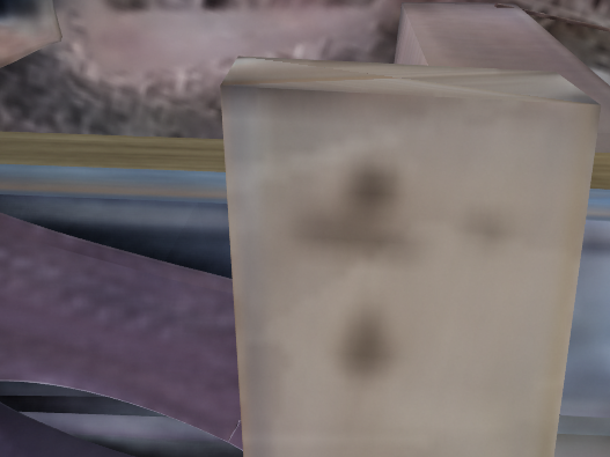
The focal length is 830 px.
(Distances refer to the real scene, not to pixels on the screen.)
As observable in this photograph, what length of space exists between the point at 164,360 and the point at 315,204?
71 millimetres

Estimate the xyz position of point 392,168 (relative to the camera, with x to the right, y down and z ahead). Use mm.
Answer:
(7, -5, 66)

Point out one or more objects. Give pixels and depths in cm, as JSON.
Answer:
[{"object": "light wooden board", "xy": [425, 174], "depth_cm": 6.6}]

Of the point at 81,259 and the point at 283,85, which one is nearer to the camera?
the point at 283,85

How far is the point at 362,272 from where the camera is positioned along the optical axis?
0.070m

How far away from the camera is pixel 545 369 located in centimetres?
7.2

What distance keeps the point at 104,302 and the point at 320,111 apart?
75 millimetres

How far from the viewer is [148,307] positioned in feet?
0.429

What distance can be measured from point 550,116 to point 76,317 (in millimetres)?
88

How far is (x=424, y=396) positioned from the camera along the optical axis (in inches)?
2.92

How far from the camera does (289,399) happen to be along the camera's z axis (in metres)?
0.076

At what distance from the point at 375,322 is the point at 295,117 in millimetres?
19

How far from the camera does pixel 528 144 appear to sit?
64 millimetres

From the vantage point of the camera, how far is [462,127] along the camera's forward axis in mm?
64

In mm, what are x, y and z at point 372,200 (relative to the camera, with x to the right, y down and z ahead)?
(5, -2, 67)

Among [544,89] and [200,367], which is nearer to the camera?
[544,89]

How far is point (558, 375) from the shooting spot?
7.2cm

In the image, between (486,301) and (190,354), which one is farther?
(190,354)
